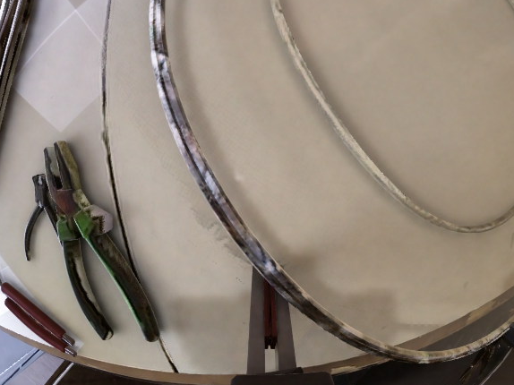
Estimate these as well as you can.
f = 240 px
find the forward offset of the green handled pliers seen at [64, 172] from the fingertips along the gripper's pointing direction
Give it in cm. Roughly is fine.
approximately 3 centimeters

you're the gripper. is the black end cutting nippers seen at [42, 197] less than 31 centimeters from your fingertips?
yes

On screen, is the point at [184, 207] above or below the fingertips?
above

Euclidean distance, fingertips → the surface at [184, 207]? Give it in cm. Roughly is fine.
approximately 6 centimeters

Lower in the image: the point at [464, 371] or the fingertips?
the point at [464, 371]

